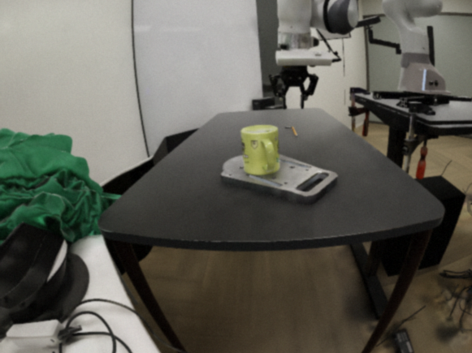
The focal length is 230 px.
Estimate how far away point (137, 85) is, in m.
1.361
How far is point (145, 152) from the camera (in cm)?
148.5
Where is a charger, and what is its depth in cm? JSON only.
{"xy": [77, 329], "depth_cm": 15.3}
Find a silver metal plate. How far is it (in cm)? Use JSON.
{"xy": [289, 170], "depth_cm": 53.1}
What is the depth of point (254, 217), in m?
0.395
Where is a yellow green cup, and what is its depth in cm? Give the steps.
Pixel: (255, 157)
Endpoints: (259, 124), (261, 175)
Size in the image = √((261 − 259)² + (175 − 124)²) = 51 px
Real size ≈ 12.2 cm
Depth = focal length × real size ÷ size in the image = 230 × 12.2 ÷ 51 = 55.0 cm
